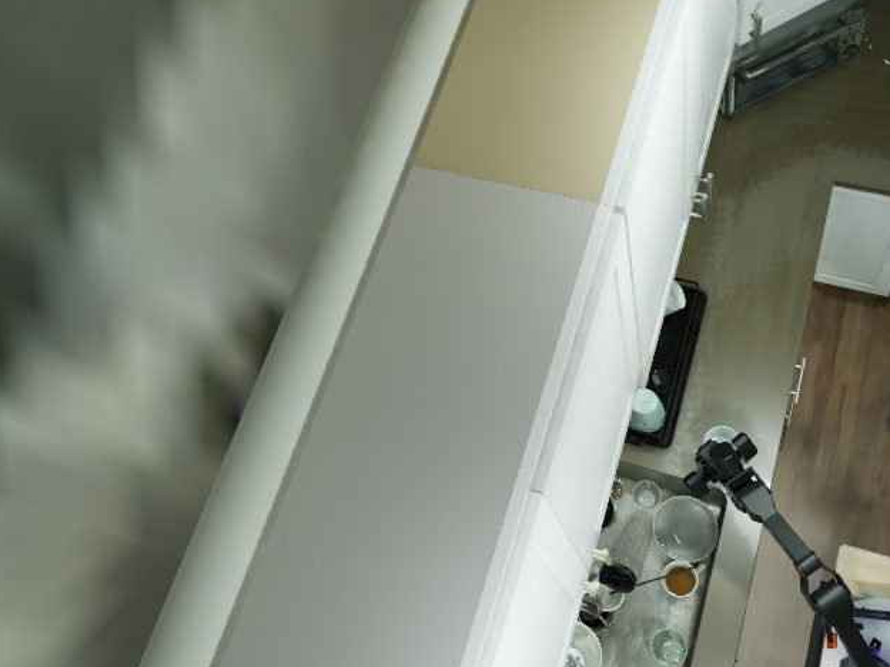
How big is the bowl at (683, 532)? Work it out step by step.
Physical span ≈ 16.3 cm
Edge pixels: (686, 496), (686, 561)
Apparent span = 561 - 496 = 65 px
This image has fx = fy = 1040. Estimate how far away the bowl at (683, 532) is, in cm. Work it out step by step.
Distance = focal length · physical span / apparent span = 1040 · 16.3 / 65 = 260.8 cm
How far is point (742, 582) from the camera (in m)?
2.484
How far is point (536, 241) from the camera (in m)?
1.495
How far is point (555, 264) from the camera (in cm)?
147.4
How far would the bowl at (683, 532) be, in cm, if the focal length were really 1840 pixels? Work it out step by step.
Distance = focal length · physical span / apparent span = 1840 · 16.3 / 65 = 461.4 cm
